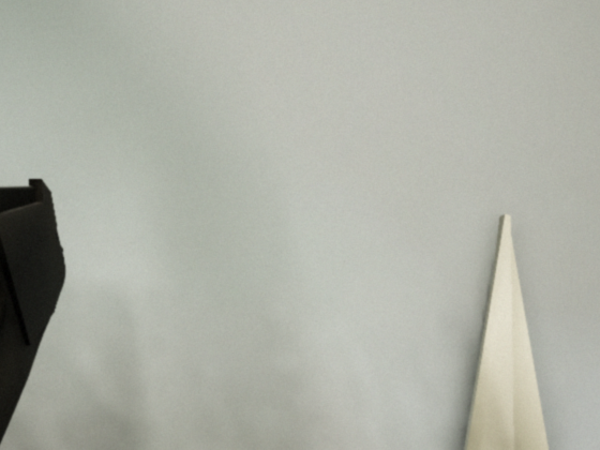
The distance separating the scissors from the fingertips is eleven centimetres.
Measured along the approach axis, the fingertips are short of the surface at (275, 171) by nine centimetres.
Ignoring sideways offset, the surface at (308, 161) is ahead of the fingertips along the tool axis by nine centimetres.
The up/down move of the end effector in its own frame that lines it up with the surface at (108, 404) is seven centimetres down.
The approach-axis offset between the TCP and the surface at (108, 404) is four centimetres.
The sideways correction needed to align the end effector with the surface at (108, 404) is six centimetres left.
